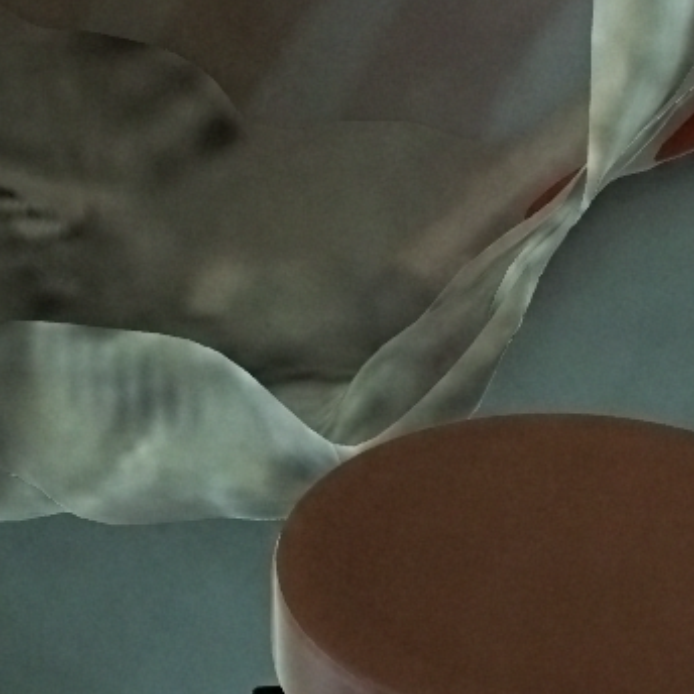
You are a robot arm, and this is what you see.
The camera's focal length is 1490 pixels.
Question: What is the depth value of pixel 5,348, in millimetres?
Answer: 262 mm or so.

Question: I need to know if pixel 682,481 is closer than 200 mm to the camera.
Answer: Yep

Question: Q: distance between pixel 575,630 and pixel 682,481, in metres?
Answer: Looks like 0.026 m.

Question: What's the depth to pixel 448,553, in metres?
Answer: The camera is 0.123 m from pixel 448,553.

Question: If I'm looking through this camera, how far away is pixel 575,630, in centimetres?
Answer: Around 11.2 cm.

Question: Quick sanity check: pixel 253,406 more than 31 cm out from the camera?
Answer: Nope

